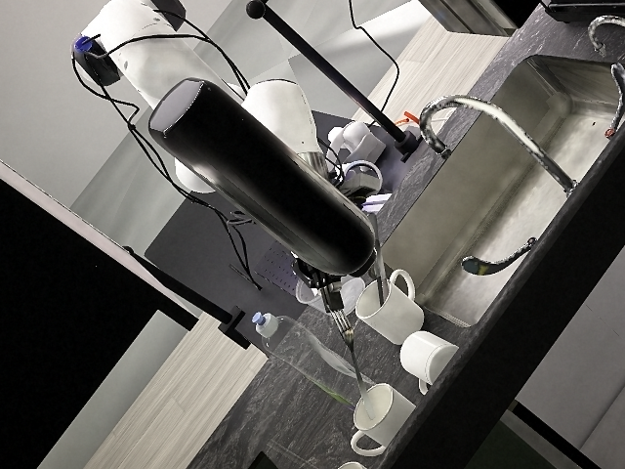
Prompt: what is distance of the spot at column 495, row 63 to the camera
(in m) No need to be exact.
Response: 2.0 metres.

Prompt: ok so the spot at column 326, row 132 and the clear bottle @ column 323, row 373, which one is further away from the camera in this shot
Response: The spot at column 326, row 132.

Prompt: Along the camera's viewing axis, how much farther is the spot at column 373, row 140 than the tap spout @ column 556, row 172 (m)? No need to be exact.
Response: 0.9 metres.

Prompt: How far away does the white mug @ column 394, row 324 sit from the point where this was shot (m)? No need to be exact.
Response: 1.7 metres.

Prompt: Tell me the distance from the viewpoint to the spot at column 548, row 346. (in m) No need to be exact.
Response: 1.5 metres.

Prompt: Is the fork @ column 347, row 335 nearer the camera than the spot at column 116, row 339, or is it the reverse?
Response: The spot at column 116, row 339.

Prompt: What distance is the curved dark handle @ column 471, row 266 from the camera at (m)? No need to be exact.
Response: 1.5 metres.

